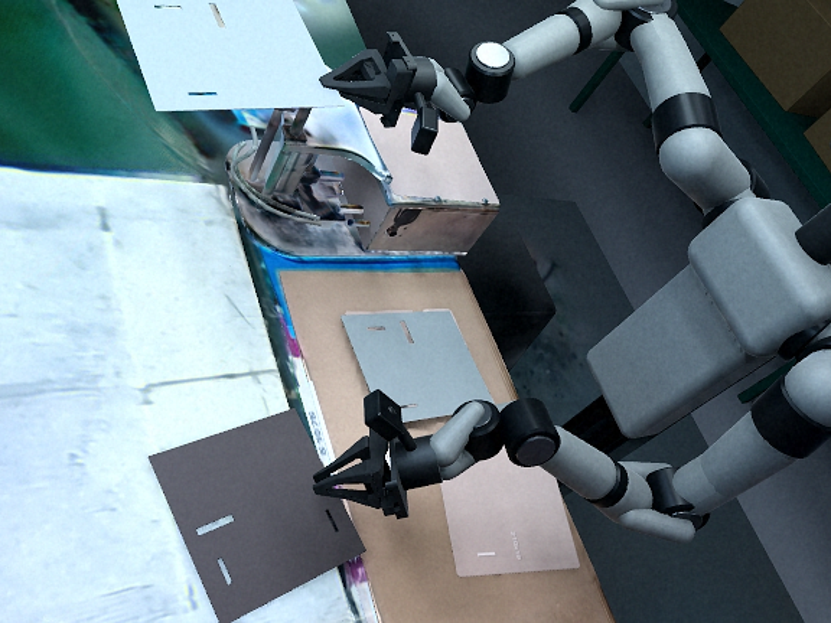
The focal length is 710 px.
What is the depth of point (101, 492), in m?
0.777
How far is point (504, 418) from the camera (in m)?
0.826
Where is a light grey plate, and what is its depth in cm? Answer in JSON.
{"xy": [207, 56], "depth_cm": 79.2}
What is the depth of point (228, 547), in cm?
80.7
